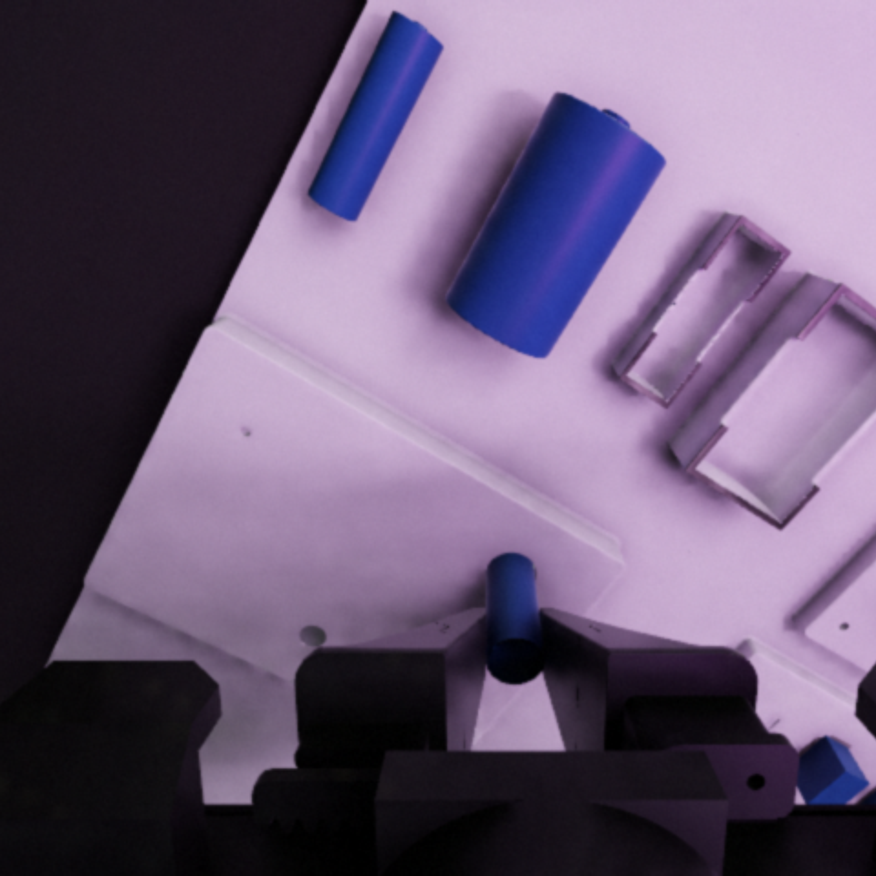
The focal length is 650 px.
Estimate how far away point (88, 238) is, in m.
0.196
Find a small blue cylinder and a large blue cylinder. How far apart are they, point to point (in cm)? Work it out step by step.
Small blue cylinder: pixel (391, 57), depth ~ 15.9 cm
Large blue cylinder: pixel (568, 212), depth ~ 15.5 cm
Gap across the image ~ 5.8 cm
Depth gap = 15.9 - 15.5 = 0.4 cm
Total distance = sqrt(gap across the image**2 + depth gap**2) = sqrt(5.8**2 + 0.4**2) = 5.8 cm
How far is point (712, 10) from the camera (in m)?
0.167
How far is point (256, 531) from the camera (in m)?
0.211
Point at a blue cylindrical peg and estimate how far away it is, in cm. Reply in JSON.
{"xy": [515, 641], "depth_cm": 17.5}
